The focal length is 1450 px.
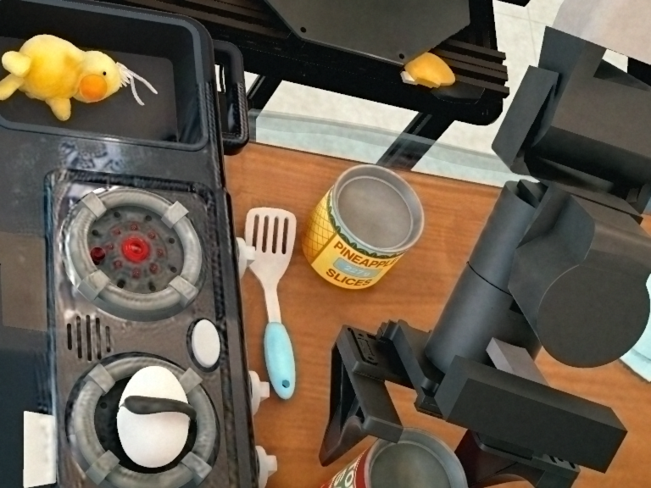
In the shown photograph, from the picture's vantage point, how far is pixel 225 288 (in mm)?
876

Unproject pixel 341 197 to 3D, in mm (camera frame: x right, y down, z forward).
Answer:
(10, -30, 937)

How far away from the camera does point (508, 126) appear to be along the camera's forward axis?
757 mm

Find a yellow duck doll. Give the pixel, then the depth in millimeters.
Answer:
(47, 61), 896 millimeters

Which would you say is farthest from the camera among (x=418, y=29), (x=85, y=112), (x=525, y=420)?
(x=418, y=29)

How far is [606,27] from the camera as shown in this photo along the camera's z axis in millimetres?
715

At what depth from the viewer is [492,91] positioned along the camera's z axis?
3.619 feet

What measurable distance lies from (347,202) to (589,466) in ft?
0.927

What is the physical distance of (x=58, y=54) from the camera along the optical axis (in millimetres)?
900

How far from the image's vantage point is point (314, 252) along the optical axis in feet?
3.125

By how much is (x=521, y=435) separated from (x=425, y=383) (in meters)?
0.072

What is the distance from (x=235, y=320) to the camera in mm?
868

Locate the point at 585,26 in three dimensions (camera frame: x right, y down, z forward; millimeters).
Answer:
(129, -108, 720)

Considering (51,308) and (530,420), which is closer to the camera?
(530,420)

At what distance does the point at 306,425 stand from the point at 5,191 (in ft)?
0.767

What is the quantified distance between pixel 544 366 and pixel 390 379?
238mm

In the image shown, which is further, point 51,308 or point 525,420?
point 51,308

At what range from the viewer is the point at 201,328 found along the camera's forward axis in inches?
33.63

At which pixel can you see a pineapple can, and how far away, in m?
[360,198], 0.943 m

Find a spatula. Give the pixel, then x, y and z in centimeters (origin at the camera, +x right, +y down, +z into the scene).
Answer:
(276,342), at (-3.1, 6.2, 91.3)

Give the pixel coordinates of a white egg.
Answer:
(159, 402)
